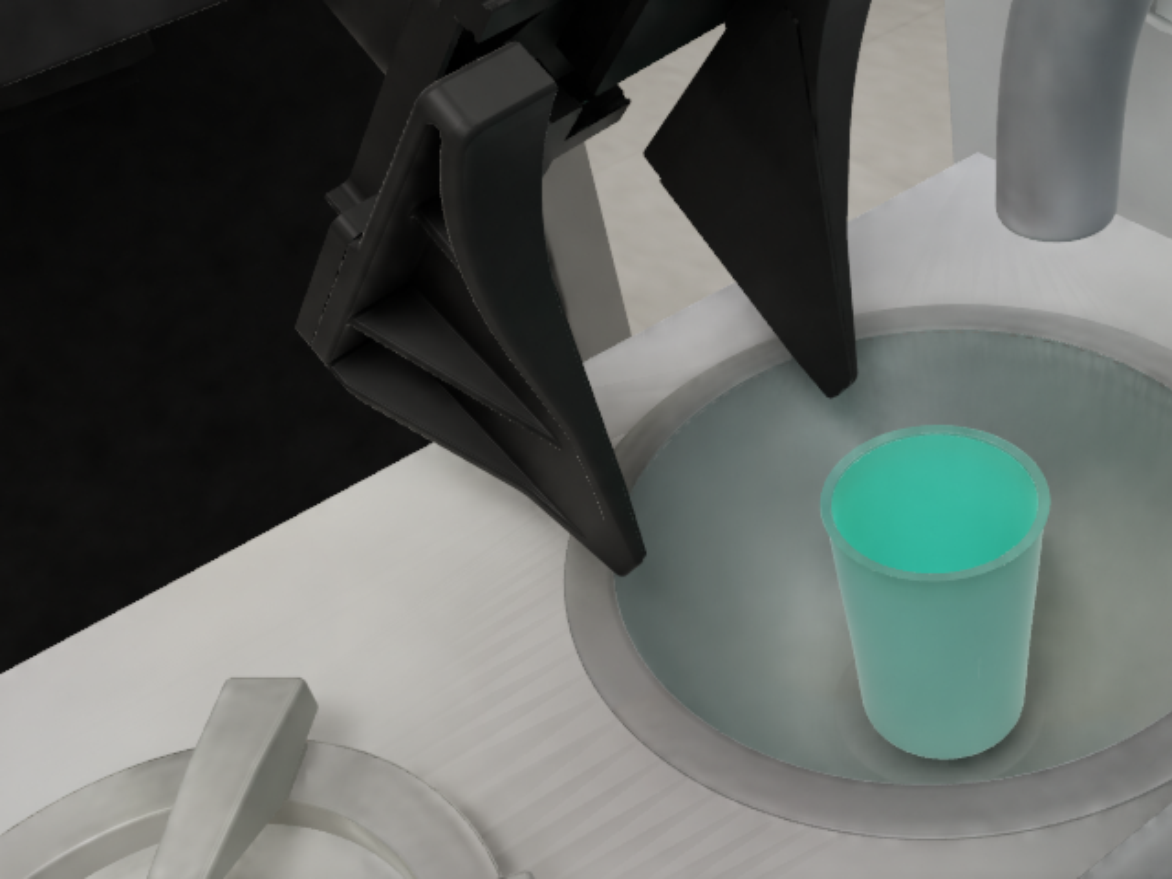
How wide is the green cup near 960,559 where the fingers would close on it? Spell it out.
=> forty-three millimetres
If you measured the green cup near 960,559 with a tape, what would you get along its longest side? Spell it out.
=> seventy-seven millimetres
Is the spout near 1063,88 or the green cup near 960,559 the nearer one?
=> the spout
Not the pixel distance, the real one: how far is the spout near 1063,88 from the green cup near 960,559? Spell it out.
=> one hundred sixty millimetres
